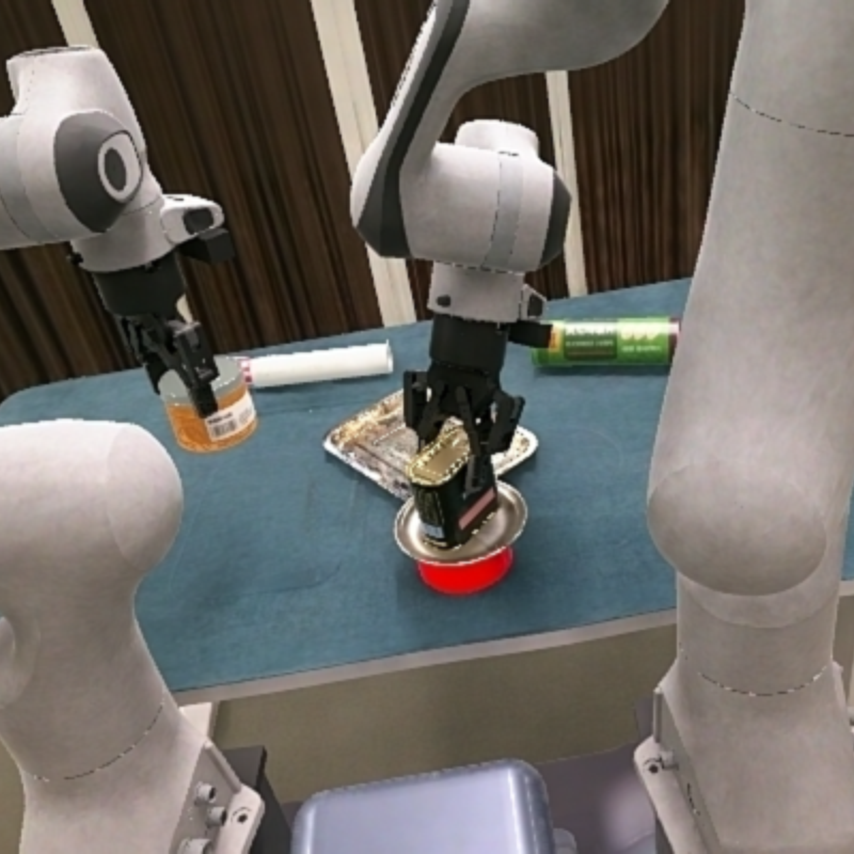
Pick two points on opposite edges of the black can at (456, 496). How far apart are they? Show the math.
Physical size ~ 11.5 cm
Endpoints: (440, 433), (469, 542)
Apparent size = sqrt((469 - 440)**2 + (542 - 433)**2) = 113 px
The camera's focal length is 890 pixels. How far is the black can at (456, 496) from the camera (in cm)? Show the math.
Depth = focal length * physical size / apparent size = 890 * 11.5 / 113 = 90.6 cm
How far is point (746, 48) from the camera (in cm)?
41.3
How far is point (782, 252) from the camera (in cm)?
42.9
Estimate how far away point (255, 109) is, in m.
1.50
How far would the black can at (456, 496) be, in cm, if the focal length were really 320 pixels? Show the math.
Depth = focal length * physical size / apparent size = 320 * 11.5 / 113 = 32.6 cm
